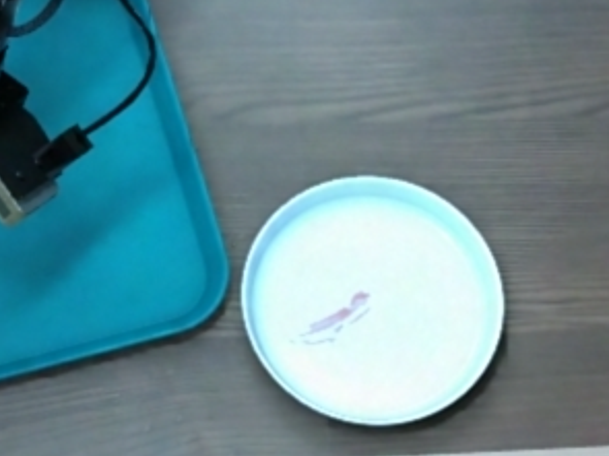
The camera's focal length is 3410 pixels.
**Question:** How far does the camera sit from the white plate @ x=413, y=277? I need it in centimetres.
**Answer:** The camera sees the white plate @ x=413, y=277 at a depth of 242 cm.

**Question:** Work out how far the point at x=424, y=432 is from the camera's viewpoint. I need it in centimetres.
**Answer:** The camera is separated from the point at x=424, y=432 by 238 cm.

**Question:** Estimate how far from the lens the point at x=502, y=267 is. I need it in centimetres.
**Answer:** The camera sees the point at x=502, y=267 at a depth of 243 cm.

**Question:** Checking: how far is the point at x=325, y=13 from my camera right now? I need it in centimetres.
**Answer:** The range from the camera to the point at x=325, y=13 is 249 cm.

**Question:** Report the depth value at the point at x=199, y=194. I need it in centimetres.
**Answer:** Measured from the camera, the point at x=199, y=194 is 241 cm away.

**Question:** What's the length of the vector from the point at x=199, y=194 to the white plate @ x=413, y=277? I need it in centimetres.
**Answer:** Going straight from the point at x=199, y=194 to the white plate @ x=413, y=277 covers 16 cm.

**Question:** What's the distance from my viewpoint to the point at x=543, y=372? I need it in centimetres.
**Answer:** The distance between the lens and the point at x=543, y=372 is 241 cm.

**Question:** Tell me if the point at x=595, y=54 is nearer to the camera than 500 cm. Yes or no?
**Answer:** Yes.

